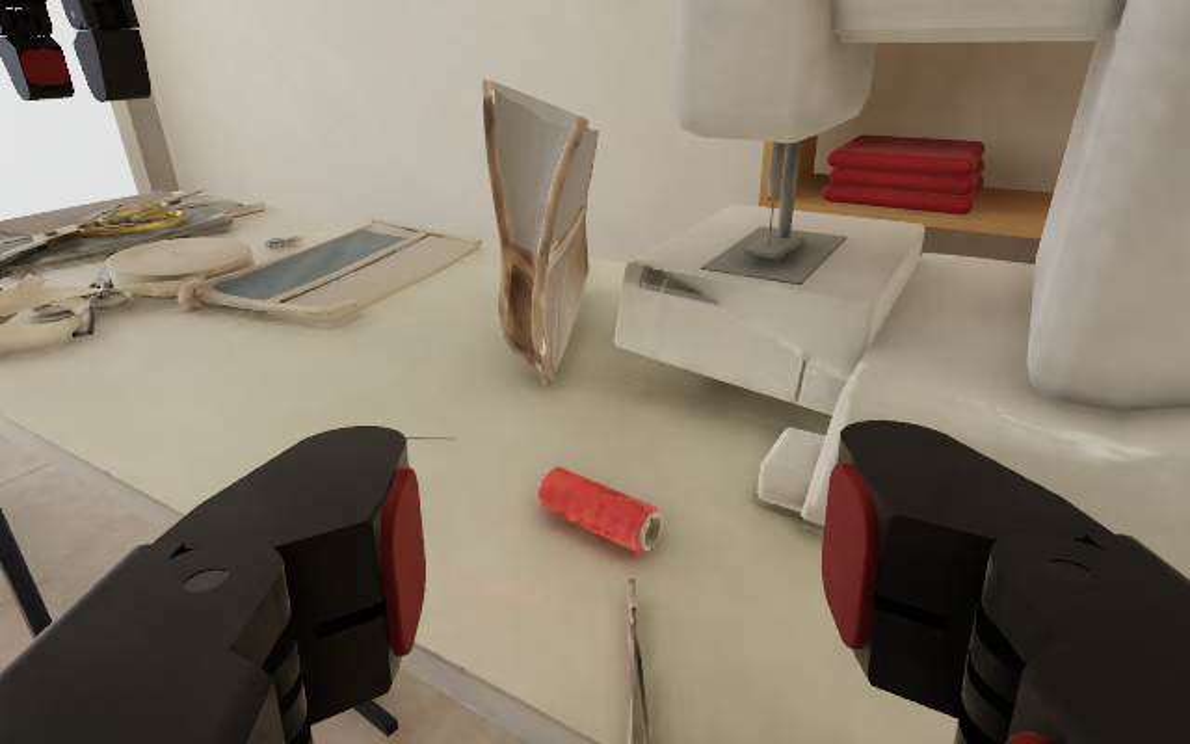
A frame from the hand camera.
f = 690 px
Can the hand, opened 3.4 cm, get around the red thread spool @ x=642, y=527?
yes
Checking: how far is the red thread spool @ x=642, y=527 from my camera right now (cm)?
25.3 cm
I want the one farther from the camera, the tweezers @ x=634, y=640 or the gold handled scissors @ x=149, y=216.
the gold handled scissors
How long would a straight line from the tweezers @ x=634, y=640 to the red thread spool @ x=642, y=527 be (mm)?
48 mm
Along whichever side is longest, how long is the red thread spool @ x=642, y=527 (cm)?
5.2 cm
